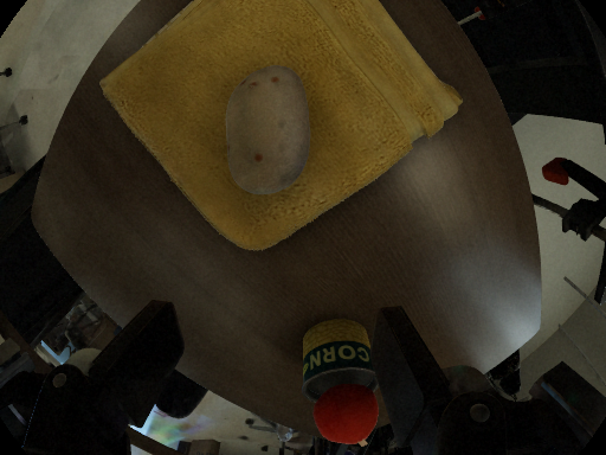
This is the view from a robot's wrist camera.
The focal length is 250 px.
The Euclidean distance from the gripper fingertips to the beige oval toy at 256,108 is 8 centimeters.
Depth aside, aligning with the spot at pixel 530,308 needs a move of 33 centimeters to the right and 12 centimeters down.
Along the tool axis, the spot at pixel 530,308 sits beyond the tool tip by 12 centimeters.
